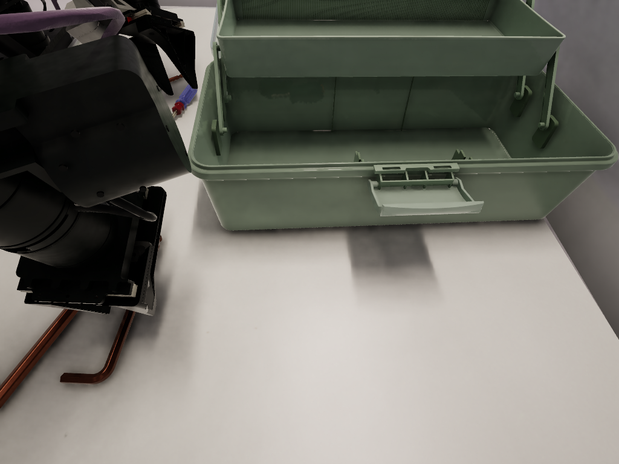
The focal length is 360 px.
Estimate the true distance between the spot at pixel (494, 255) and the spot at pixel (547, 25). about 275 millimeters
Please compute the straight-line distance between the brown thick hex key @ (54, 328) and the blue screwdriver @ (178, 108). about 354 millimeters
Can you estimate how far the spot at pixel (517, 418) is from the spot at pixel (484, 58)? about 369 millimeters
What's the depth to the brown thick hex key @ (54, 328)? about 327 millimeters
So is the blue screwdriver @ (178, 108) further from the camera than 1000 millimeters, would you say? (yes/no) no
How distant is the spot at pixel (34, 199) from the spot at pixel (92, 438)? about 209 millimeters
